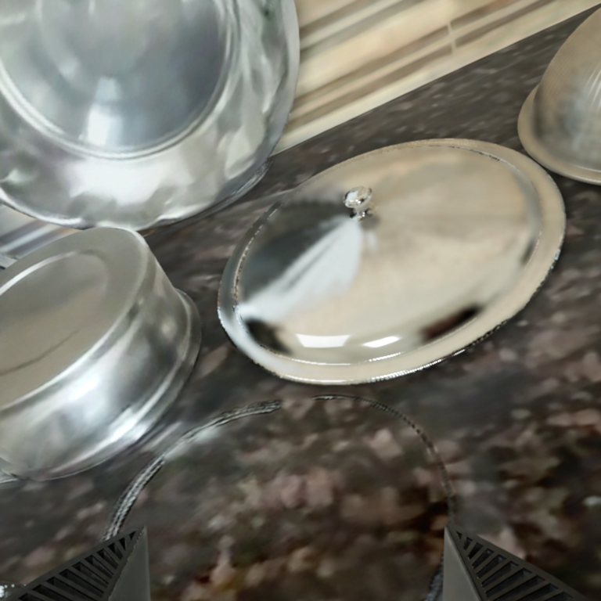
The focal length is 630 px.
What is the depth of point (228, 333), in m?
0.386
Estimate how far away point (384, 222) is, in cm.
36.7
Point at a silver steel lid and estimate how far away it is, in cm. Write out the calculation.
Location: (333, 275)
Opposite edges: (223, 330), (560, 194)
Size in the image = sqrt((560 - 223)^2 + (330 - 194)^2) = 363 px
Physical size ≈ 21.4 cm
Depth = focal length * physical size / size in the image = 630 * 21.4 / 363 = 37.1 cm
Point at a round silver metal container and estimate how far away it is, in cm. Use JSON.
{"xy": [77, 357], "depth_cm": 32.5}
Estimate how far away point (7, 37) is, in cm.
44.2
